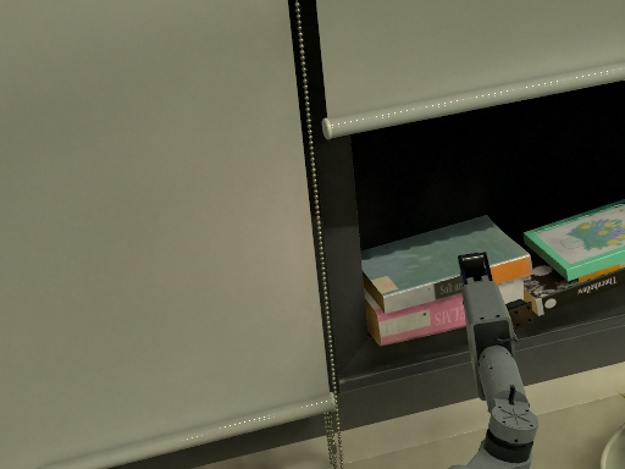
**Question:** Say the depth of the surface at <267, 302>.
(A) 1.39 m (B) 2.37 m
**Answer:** A

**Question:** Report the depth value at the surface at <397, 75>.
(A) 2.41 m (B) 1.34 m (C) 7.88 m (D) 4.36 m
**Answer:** B

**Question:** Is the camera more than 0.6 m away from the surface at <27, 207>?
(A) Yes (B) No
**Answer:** A

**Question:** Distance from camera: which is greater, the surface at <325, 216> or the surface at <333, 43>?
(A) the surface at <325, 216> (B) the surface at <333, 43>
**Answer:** A

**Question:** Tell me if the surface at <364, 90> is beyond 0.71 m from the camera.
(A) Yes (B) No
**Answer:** A

